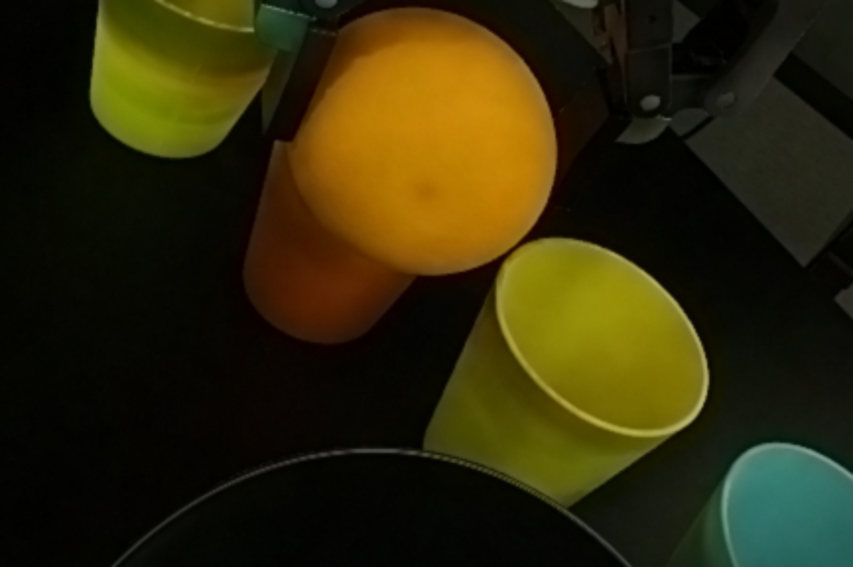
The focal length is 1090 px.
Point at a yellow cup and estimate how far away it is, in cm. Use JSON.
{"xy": [584, 367], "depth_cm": 40.0}
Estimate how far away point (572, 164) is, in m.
0.297
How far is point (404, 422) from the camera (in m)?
0.394
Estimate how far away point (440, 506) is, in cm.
29.0
